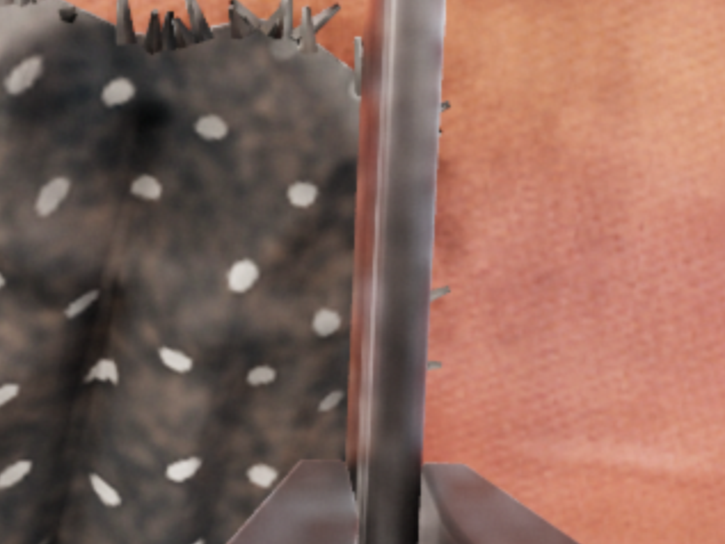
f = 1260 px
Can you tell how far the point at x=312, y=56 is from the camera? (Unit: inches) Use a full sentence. In this image, the depth of the point at x=312, y=56 is roughly 5.9 in.
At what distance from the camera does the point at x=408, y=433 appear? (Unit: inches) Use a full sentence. From the viewpoint of this photo, the point at x=408, y=433 is 4.1 in away.
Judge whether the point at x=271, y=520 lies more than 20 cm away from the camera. No.
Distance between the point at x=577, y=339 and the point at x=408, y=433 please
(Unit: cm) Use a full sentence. The straight-line distance between the point at x=577, y=339 and the point at x=408, y=433 is 6.7 cm.
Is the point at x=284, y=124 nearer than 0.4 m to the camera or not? Yes.
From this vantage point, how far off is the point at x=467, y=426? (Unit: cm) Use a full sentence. Relative to the camera, the point at x=467, y=426 sits at a depth of 16.7 cm.
